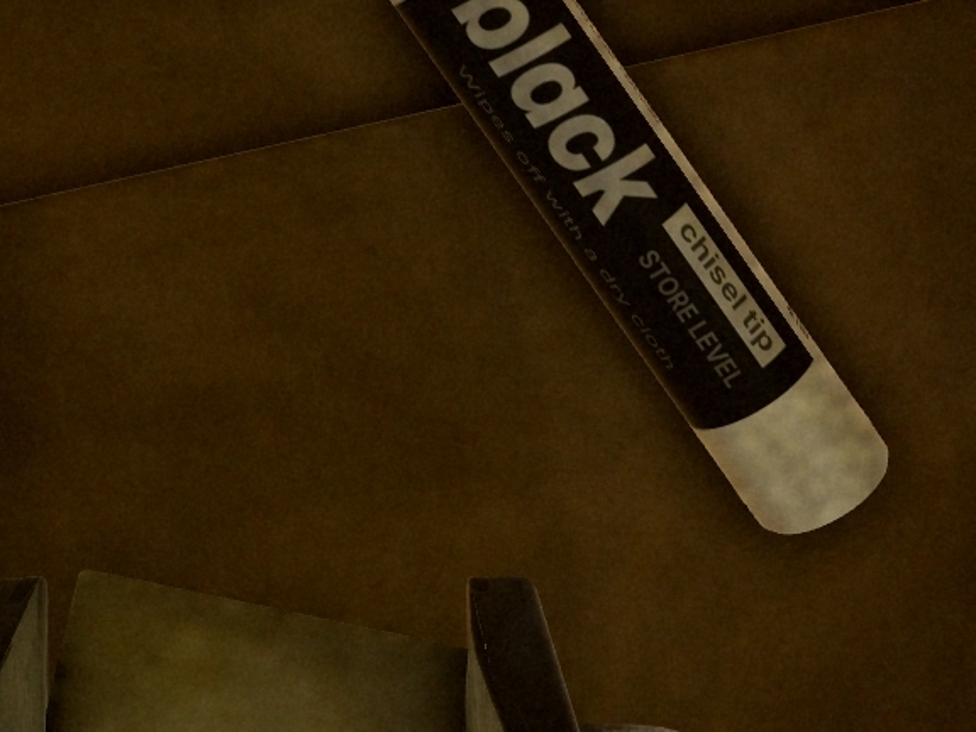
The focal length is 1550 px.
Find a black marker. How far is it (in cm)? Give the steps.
Position in the image: (739, 314)
Opposite edges: (586, 279), (709, 192)
Apparent size = √((709 - 586)² + (279 - 192)²) = 151 px
True size ≈ 1.8 cm
Distance from the camera = focal length · true size / apparent size = 1550 · 1.8 / 151 = 18.5 cm
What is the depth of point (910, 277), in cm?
19.6
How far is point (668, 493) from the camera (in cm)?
20.7
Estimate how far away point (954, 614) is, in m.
0.21
